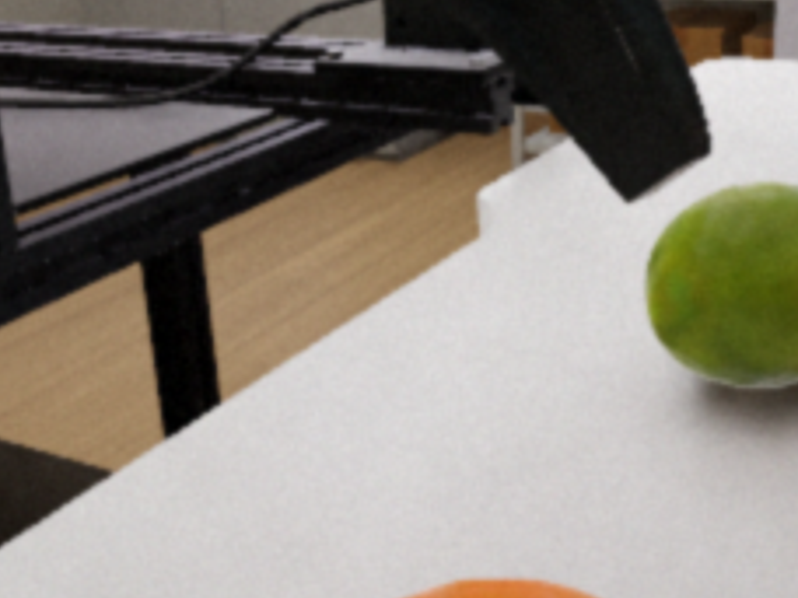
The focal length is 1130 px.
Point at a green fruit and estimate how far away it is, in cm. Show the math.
Position in the image: (747, 260)
Edges: (766, 181), (766, 388)
Apparent span = 388 - 181 = 207 px
Real span ~ 6.4 cm
Distance from the camera = focal length * real span / apparent span = 1130 * 6.4 / 207 = 34.9 cm
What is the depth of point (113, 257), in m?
0.523
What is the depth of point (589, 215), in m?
0.547
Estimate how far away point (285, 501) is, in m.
0.317
